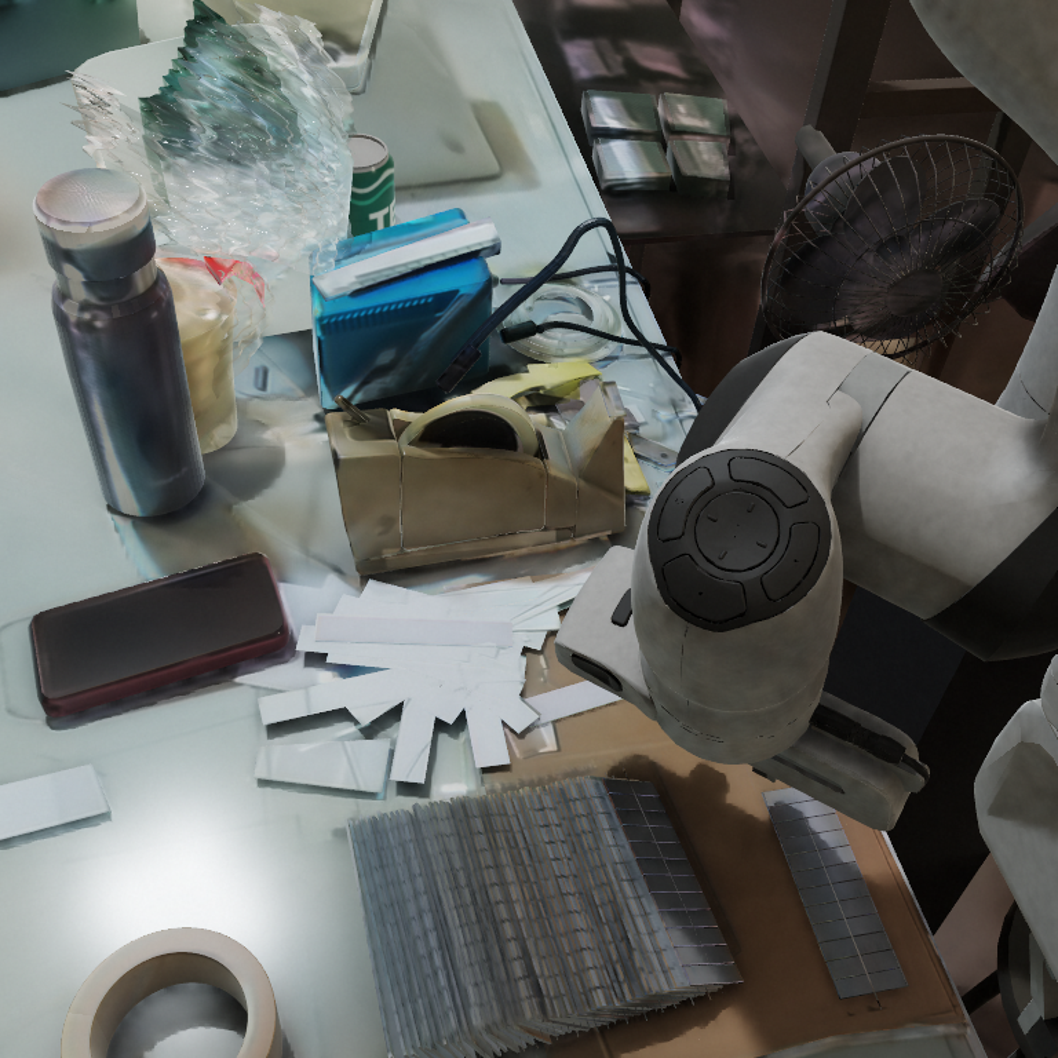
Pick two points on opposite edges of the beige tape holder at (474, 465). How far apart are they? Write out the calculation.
Actual size ≈ 19.5 cm
Endpoints: (337, 487), (624, 441)
Apparent size = √((624 − 337)² + (487 − 441)²) = 291 px
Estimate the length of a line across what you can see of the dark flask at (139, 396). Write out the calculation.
Actual size ≈ 7.2 cm
Endpoints: (77, 408), (188, 388)
Apparent size = √((188 − 77)² + (408 − 388)²) = 113 px
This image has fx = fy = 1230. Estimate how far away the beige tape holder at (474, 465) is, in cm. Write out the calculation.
Depth = focal length × actual size ÷ apparent size = 1230 × 19.5 ÷ 291 = 82.4 cm
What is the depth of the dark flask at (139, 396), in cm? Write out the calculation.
Depth = focal length × actual size ÷ apparent size = 1230 × 7.2 ÷ 113 = 78.4 cm
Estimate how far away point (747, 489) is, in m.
0.47
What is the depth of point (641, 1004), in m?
0.63
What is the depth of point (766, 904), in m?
0.69
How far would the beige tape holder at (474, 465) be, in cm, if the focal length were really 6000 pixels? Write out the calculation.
Depth = focal length × actual size ÷ apparent size = 6000 × 19.5 ÷ 291 = 402.1 cm
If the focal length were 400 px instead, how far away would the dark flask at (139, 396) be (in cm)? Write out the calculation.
Depth = focal length × actual size ÷ apparent size = 400 × 7.2 ÷ 113 = 25.5 cm
